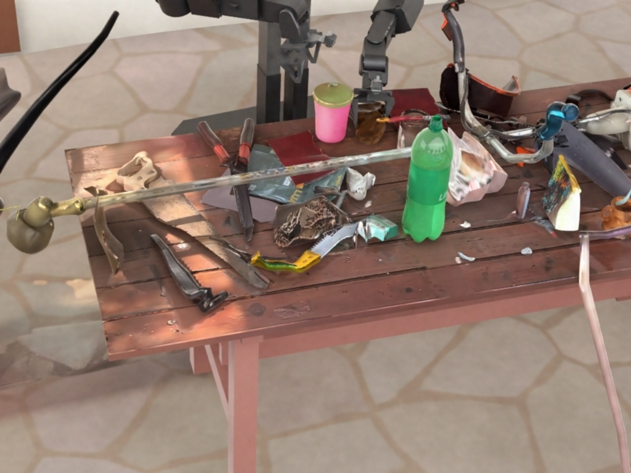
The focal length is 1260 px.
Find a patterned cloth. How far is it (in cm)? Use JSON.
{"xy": [325, 214], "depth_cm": 305.2}
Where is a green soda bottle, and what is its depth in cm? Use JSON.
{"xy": [435, 151], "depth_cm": 287.4}
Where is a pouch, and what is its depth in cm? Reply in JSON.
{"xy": [563, 215], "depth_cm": 305.3}
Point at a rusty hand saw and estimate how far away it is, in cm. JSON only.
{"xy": [198, 226], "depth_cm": 304.4}
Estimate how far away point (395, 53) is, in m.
5.16
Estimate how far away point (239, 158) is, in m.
3.21
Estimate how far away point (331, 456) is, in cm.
352.1
